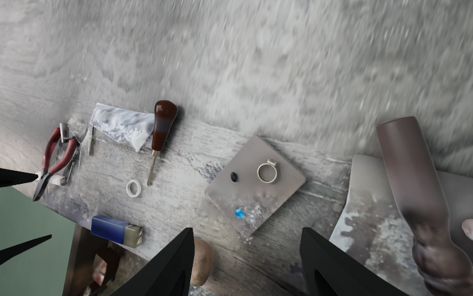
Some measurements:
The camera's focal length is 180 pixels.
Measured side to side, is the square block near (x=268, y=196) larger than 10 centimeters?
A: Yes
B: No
B
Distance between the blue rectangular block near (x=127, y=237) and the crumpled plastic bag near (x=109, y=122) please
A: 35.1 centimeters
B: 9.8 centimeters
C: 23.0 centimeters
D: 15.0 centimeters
D
